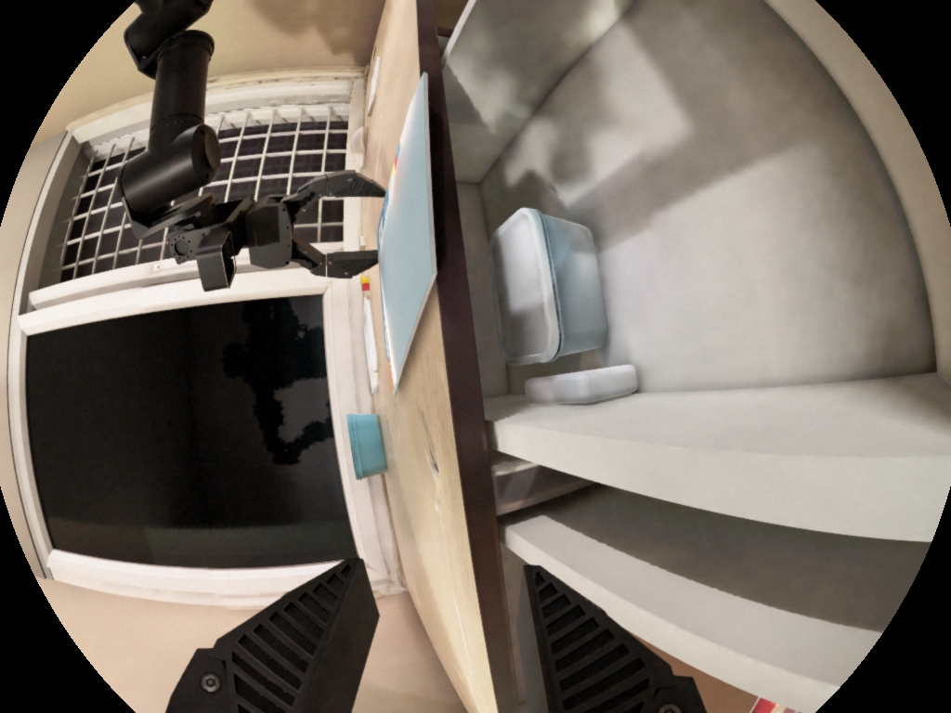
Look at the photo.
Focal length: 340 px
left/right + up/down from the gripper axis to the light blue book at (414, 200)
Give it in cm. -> left by 3.6, then up by 14.6
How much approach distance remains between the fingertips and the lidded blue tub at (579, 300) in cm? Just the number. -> 21.6
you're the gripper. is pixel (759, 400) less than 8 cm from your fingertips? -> no
